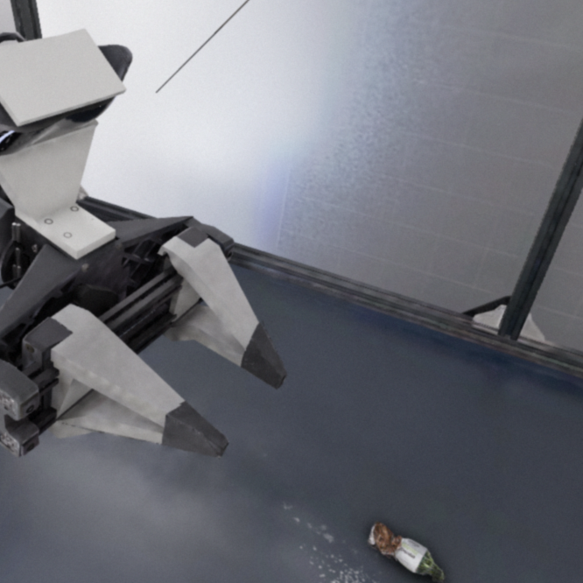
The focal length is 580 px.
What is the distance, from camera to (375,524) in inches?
17.34

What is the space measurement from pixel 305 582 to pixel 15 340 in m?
0.28

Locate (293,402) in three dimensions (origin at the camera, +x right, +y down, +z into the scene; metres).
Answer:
(0.002, 0.104, 0.546)

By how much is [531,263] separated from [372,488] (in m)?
0.26

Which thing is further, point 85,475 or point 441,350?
point 441,350

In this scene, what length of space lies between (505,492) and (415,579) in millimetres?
118

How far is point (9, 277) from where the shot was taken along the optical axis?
0.29m

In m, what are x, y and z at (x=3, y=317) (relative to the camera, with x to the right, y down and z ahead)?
(-0.121, 0.011, 0.242)

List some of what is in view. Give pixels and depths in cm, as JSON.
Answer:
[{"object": "candy", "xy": [407, 554], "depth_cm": 42.0}]

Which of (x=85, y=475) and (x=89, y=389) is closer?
(x=89, y=389)

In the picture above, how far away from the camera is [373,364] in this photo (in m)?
0.60

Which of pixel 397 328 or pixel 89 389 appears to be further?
pixel 397 328

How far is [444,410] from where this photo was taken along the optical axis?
553 mm

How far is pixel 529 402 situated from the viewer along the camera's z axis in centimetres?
57.2

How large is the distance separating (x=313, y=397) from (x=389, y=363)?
0.317ft

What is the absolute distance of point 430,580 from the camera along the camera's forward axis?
420mm

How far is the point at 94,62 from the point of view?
0.801 feet

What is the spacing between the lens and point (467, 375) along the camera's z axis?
1.951 ft
